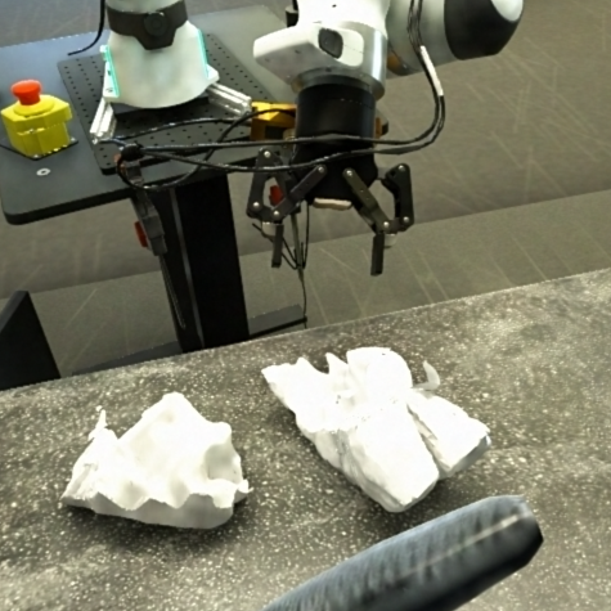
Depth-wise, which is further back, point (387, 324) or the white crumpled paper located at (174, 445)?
Point (387, 324).
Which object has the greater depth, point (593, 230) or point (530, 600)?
Point (593, 230).
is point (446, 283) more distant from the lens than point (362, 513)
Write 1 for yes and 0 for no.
1
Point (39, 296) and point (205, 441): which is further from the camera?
Point (39, 296).
